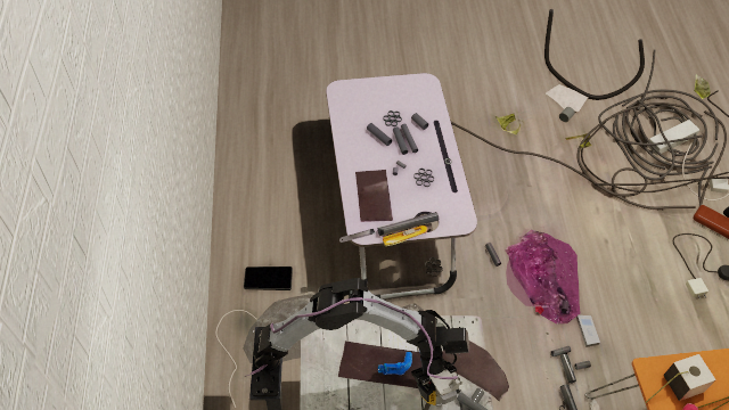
how far is the surface at [624, 338] from the black phone at pixel [269, 280] in real life
No need to be exact.
Answer:
~1.2 m.
how far is the folding side table at pixel [448, 202] from the surface at [310, 366] in real life
No need to be exact.
Answer:
~0.7 m.
how far is the surface at [435, 202] from the purple plastic bag at pixel [546, 262] in real life
No need to be exact.
Answer:
~0.5 m.
how far is the surface at [98, 2] from the white paper at pixel [575, 99] in real life
No need to be exact.
Answer:
~2.2 m.
